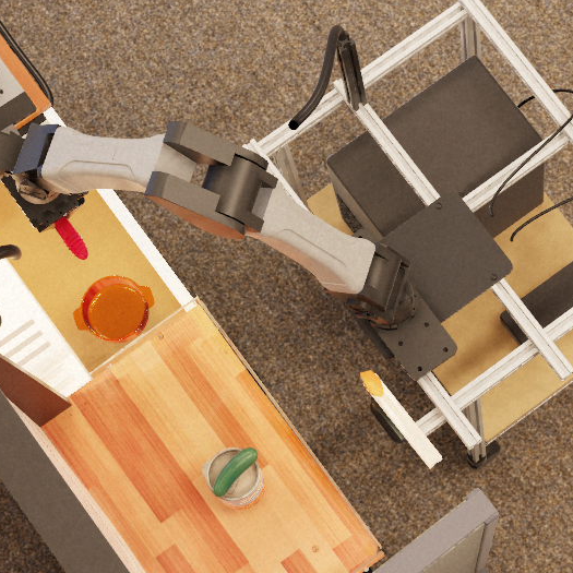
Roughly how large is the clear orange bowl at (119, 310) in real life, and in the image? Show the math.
Actual span ≈ 8.8 cm
Edges: (83, 295), (147, 322)
Span in the image = √((147 - 83)² + (322 - 295)²) = 69 px
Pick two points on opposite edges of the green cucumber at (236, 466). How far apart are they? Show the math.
Actual span ≈ 7.0 cm
Edges: (213, 492), (254, 448)
Span in the image = √((254 - 213)² + (492 - 448)²) = 60 px
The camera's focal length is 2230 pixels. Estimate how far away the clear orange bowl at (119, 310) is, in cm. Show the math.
Depth = focal length · actual span / span in the image = 2230 · 8.8 / 69 = 284.4 cm
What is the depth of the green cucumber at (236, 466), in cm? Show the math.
Depth = focal length · actual span / span in the image = 2230 · 7.0 / 60 = 260.2 cm
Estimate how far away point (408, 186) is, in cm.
293.0
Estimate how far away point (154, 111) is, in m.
3.424
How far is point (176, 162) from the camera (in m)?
2.458
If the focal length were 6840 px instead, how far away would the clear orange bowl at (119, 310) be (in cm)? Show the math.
Depth = focal length · actual span / span in the image = 6840 · 8.8 / 69 = 872.3 cm
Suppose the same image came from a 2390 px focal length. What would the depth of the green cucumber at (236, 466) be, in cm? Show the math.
Depth = focal length · actual span / span in the image = 2390 · 7.0 / 60 = 278.8 cm
